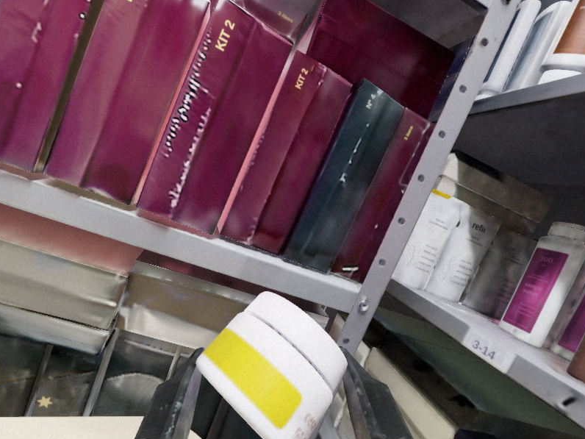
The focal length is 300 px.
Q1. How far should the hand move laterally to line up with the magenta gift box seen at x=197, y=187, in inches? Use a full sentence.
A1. Relative to the jaws, the side-to-side position of the magenta gift box seen at x=197, y=187 is 3in left.

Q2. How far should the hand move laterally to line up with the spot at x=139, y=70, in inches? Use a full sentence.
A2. Relative to the jaws, the side-to-side position of the spot at x=139, y=70 is 5in left.

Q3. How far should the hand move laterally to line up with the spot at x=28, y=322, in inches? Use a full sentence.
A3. Relative to the jaws, the side-to-side position of the spot at x=28, y=322 is 10in left.

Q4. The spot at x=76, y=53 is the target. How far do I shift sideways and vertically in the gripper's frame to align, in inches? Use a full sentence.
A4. The in-plane displacement from the gripper axis to the spot at x=76, y=53 amounts to 6in left and 7in up.

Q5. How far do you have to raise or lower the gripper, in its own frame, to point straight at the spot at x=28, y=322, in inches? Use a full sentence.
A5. For the arm to point straight at the spot at x=28, y=322, its up/down shift in gripper coordinates is 3in down.

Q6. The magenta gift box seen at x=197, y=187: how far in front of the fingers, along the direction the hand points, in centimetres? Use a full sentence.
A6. The gripper's remaining advance to be level with the magenta gift box seen at x=197, y=187 is 15cm.

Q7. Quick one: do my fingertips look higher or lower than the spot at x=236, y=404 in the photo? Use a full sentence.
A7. The fingertips are higher in the photo.

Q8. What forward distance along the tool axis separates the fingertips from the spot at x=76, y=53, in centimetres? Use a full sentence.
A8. Counting only the direction the gripper points, the spot at x=76, y=53 is ahead of the jaw tips by 13cm.

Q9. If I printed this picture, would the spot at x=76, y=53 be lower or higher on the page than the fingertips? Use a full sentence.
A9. In the picture, the spot at x=76, y=53 appears higher than the fingertips.

